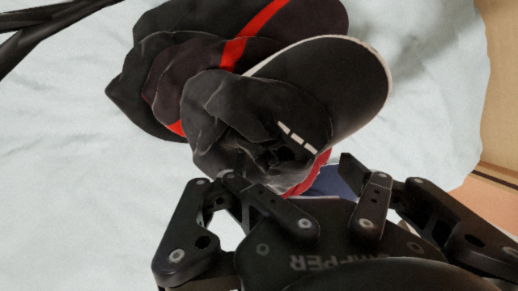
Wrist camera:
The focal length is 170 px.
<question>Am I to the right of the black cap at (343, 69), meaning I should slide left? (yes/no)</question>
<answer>No.</answer>
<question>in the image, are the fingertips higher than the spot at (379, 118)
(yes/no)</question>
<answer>No.</answer>
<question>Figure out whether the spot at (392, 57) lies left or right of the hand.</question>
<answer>Right.</answer>
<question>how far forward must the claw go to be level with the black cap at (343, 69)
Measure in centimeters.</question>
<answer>0.9 cm.</answer>
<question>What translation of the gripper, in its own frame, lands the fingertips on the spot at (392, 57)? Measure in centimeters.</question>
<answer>Right by 20.1 cm, up by 10.3 cm, forward by 17.6 cm.</answer>
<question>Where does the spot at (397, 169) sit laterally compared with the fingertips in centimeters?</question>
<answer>Right by 29.2 cm.</answer>
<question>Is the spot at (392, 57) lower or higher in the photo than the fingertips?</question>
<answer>Higher.</answer>
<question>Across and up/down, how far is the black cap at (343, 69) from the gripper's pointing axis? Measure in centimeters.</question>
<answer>Right by 4.3 cm, up by 7.9 cm.</answer>
